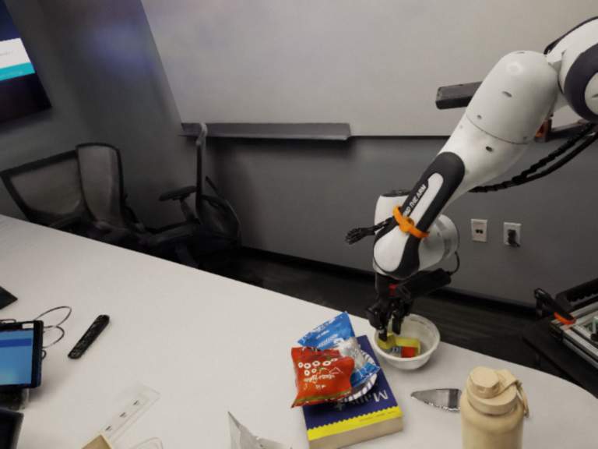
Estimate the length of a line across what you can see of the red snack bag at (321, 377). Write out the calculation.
Actual span ≈ 11.3 cm
Endpoints: (295, 377), (350, 377)
Apparent span = 350 − 295 = 55 px
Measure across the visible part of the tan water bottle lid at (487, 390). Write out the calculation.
Actual span ≈ 8.4 cm
Endpoints: (466, 390), (523, 390)
Apparent span = 523 − 466 = 57 px
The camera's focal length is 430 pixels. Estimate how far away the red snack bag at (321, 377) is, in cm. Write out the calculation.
Depth = focal length × actual span ÷ apparent span = 430 × 11.3 ÷ 55 = 88.3 cm
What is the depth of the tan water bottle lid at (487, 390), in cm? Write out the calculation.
Depth = focal length × actual span ÷ apparent span = 430 × 8.4 ÷ 57 = 63.4 cm
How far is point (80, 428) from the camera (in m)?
1.042
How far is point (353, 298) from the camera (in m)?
2.514
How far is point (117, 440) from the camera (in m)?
0.988
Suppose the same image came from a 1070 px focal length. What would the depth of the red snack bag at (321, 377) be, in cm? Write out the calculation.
Depth = focal length × actual span ÷ apparent span = 1070 × 11.3 ÷ 55 = 219.8 cm
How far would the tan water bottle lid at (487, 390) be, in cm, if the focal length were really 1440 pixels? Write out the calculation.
Depth = focal length × actual span ÷ apparent span = 1440 × 8.4 ÷ 57 = 212.2 cm
